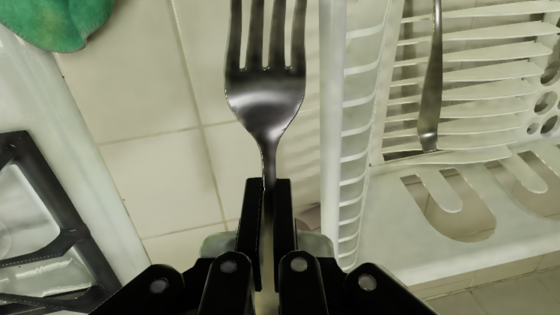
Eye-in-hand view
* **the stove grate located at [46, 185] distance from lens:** 28.5 cm
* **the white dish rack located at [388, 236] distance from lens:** 27.4 cm
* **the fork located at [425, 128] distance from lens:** 29.5 cm
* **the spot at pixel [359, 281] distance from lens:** 9.3 cm
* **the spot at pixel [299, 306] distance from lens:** 8.7 cm
